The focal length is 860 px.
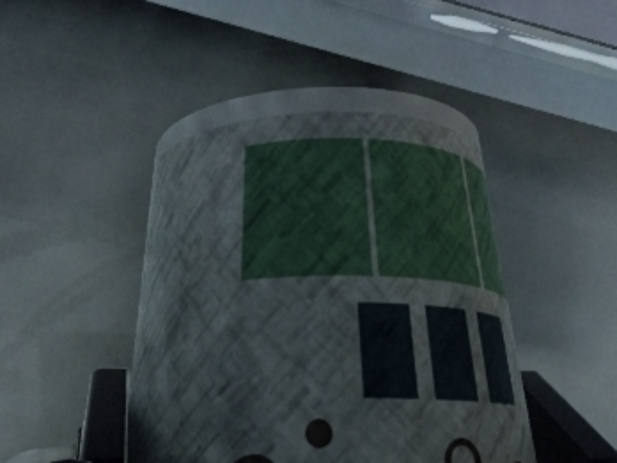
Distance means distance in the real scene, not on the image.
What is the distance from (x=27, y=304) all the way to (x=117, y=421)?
5.9cm

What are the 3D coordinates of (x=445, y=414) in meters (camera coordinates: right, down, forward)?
(0.019, 0.026, 0.125)

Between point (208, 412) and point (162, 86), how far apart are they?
0.093m

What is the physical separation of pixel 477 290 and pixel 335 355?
2.8cm

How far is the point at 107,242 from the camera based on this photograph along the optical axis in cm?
18.6

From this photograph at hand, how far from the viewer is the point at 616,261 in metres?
0.208

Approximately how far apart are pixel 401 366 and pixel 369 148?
0.034 m

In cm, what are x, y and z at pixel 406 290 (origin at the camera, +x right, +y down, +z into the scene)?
(1.4, 0.9, 12.9)

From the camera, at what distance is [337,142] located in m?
0.135

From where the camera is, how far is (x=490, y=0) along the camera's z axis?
159 mm

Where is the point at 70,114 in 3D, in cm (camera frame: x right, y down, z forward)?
(-5.3, -2.6, 18.9)

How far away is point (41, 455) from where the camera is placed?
12.6 cm

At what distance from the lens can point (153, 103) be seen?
193 millimetres

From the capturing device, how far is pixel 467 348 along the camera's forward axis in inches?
5.17

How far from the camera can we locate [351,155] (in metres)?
0.135

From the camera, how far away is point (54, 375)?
17.9 cm

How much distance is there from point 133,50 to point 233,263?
82 mm

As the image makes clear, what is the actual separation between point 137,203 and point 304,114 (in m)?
0.064
